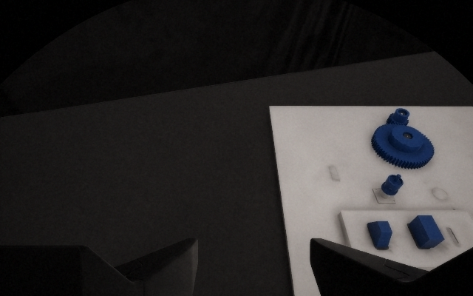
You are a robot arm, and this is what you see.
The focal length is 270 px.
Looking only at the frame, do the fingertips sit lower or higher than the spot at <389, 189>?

Lower

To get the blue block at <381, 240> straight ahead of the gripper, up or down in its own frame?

Down

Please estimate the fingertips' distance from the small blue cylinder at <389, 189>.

19.5 cm

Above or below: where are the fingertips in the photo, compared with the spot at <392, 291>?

Above

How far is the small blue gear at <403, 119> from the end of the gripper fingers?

29.4 cm

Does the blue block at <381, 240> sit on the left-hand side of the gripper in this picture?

No

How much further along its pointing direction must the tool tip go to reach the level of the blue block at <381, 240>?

10.8 cm

